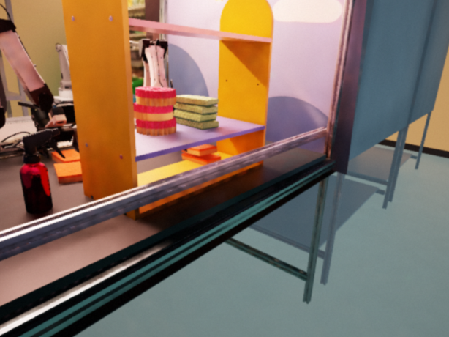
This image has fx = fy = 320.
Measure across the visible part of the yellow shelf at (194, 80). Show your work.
Physical size: about 55.1 cm
Endpoints: (73, 95), (270, 72)
Apparent size = sqrt((270 - 73)^2 + (95 - 72)^2) = 198 px
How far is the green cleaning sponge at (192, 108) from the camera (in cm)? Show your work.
Physical size: about 13.2 cm
Endpoints: (174, 108), (217, 110)
Apparent size = sqrt((217 - 174)^2 + (110 - 108)^2) = 43 px
Distance = focal length * physical size / apparent size = 320 * 13.2 / 43 = 98.2 cm
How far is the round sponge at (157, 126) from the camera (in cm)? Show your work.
Physical size: about 10.0 cm
Endpoints: (136, 128), (176, 125)
Apparent size = sqrt((176 - 136)^2 + (128 - 125)^2) = 40 px
Distance = focal length * physical size / apparent size = 320 * 10.0 / 40 = 80.0 cm
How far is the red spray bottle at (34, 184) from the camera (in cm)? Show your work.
Physical size: about 11.0 cm
Endpoints: (32, 164), (39, 213)
Apparent size = sqrt((39 - 32)^2 + (213 - 164)^2) = 49 px
Distance = focal length * physical size / apparent size = 320 * 11.0 / 49 = 71.8 cm
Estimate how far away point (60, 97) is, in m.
1.886
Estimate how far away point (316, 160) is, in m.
1.234
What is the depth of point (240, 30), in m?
1.014
